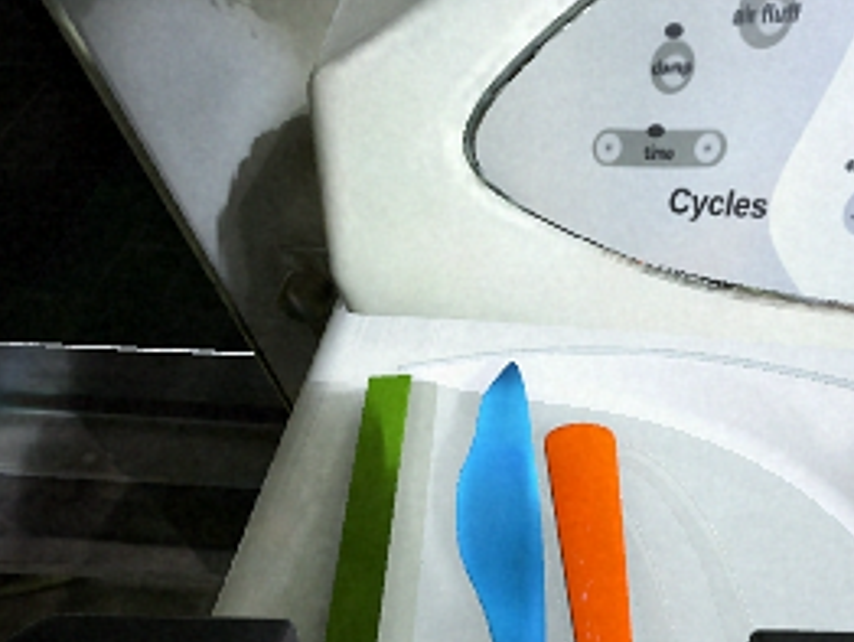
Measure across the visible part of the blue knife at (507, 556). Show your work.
True size ≈ 2.3 cm
Edges: (463, 560), (543, 554)
Size in the image = sqrt((543 - 463)^2 + (560 - 554)^2) = 80 px
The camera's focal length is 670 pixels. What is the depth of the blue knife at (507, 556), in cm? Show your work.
Depth = focal length * true size / size in the image = 670 * 2.3 / 80 = 19.3 cm
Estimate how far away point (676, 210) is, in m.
0.205
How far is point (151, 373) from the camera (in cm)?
130.6
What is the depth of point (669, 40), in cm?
18.5
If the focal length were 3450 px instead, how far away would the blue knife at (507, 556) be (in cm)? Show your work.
Depth = focal length * true size / size in the image = 3450 * 2.3 / 80 = 99.2 cm
